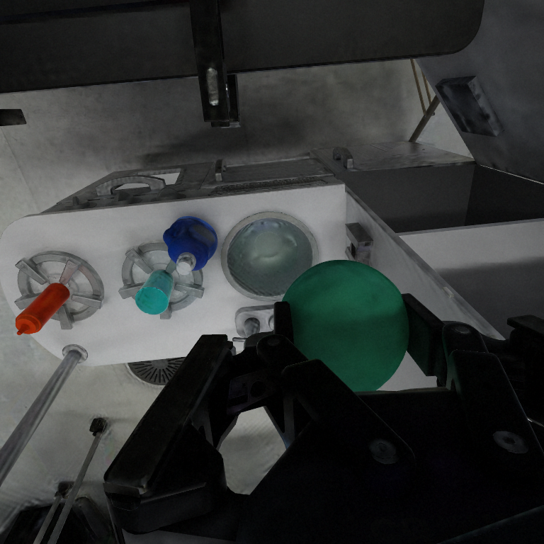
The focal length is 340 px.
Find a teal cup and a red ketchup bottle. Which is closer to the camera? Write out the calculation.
Teal cup: at (145, 299), depth ~ 53.5 cm
Red ketchup bottle: at (28, 317), depth ~ 48.4 cm
Depths: 48.4 < 53.5
Closer: red ketchup bottle
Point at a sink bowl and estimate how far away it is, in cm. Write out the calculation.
Location: (261, 246)
Edges: (233, 287), (299, 221)
Size in the image = sqrt((299 - 233)**2 + (287 - 221)**2) = 93 px
Real size ~ 16.2 cm
Distance = focal length * real size / size in the image = 340 * 16.2 / 93 = 59.2 cm
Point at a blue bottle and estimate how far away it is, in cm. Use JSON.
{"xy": [195, 237], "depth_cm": 47.1}
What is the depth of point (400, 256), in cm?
33.9
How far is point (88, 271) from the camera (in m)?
0.556
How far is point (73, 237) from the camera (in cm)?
54.1
